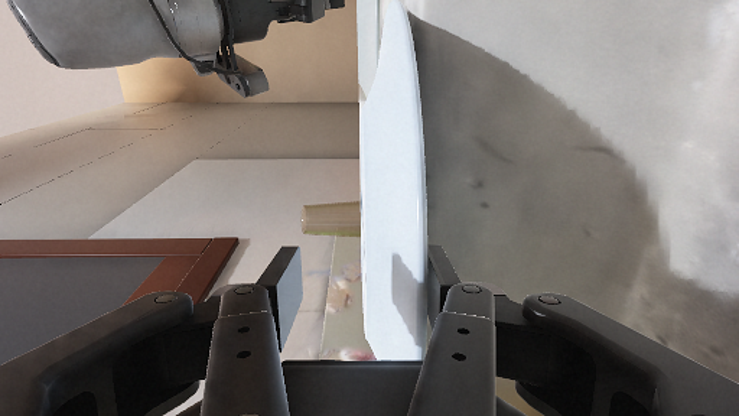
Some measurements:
Is the gap between the fingertips and the point at 566,124 smaller than 20 cm? Return a boolean. -> true
Is the gap between the fingertips and the point at 632,129 smaller than 7.5 cm? Return a boolean. -> false
Is the gap between the fingertips and the point at 540,132 smaller than 5 cm? Return a boolean. -> false
